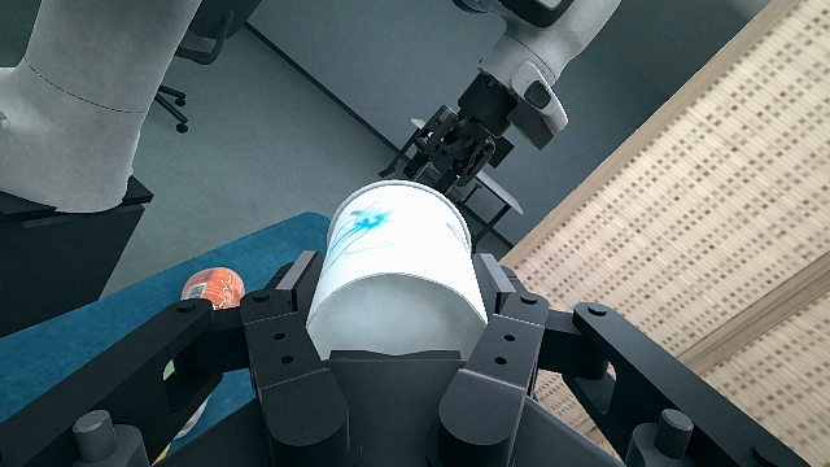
**Question:** How do I reposition the tool tip sideways and up or down so it's aimed at the point at (608, 3)?
**Answer:** Right by 23.0 cm, then up by 17.9 cm

**Question:** Tell me the sideways offset of the point at (560, 44) relative to the end effector.
**Answer:** Right by 18.3 cm

**Question:** The point at (167, 53) sits on which side of the fingers, left or right?
**Answer:** Left

**Question:** From what the wrist cam shows, up or down to be dead-on the point at (167, 53)?
**Answer:** Up

**Question:** how far forward along the gripper's axis is the point at (167, 53) relative to the finger tips
**Answer:** Approximately 31.6 cm

